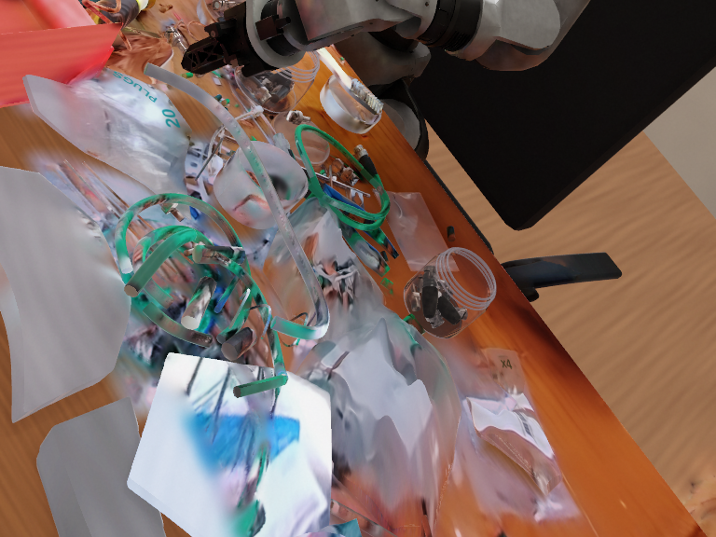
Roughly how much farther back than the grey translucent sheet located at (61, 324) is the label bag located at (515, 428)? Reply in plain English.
The label bag located at (515, 428) sits 0.214 m further back.
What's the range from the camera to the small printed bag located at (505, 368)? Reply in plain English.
0.907 m from the camera.
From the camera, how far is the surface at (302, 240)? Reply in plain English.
0.806 m or so.
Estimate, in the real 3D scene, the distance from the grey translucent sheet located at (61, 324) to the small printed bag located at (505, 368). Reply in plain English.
Somewhere around 0.448 m.
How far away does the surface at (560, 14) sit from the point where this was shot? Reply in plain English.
Roughly 0.852 m.
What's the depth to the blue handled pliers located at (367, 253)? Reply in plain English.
About 0.868 m from the camera.
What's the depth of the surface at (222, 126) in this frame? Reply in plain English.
Close to 0.863 m.
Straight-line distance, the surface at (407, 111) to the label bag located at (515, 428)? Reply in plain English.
0.487 m or so.
